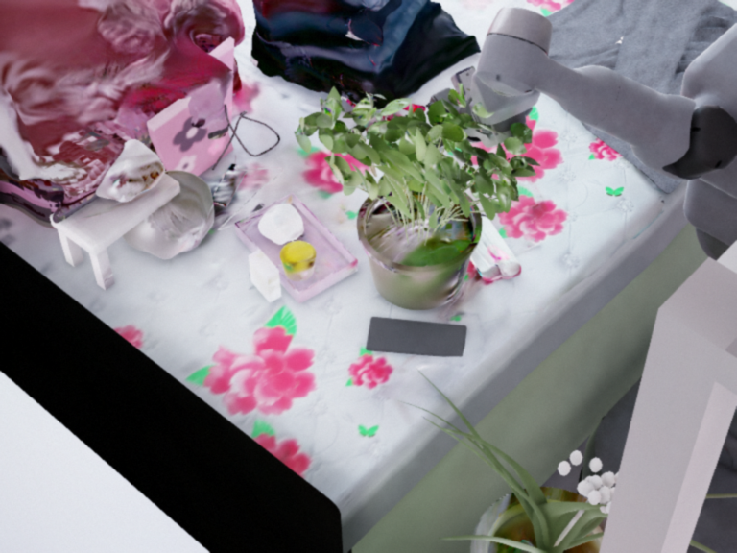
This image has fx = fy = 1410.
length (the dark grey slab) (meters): 0.17
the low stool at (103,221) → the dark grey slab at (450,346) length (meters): 0.64
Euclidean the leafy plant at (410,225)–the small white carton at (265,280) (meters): 0.27
